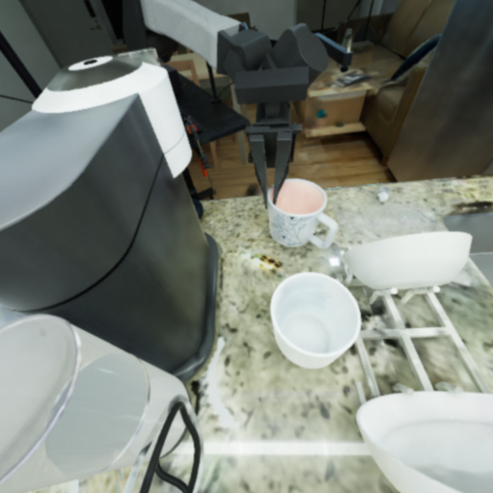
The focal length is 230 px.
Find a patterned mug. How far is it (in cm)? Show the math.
Location: (302, 205)
Edges: (302, 179), (302, 245)
Apparent size = 245 - 179 = 66 px
True size ≈ 12.0 cm
Distance = focal length * true size / apparent size = 230 * 12.0 / 66 = 41.8 cm
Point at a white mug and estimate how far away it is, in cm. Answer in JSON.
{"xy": [321, 303], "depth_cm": 30.9}
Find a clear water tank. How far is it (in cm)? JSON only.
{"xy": [106, 396], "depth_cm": 14.2}
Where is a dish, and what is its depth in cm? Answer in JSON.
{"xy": [390, 258], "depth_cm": 25.8}
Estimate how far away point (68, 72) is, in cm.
21.0
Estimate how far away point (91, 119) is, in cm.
17.9
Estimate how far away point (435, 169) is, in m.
1.300
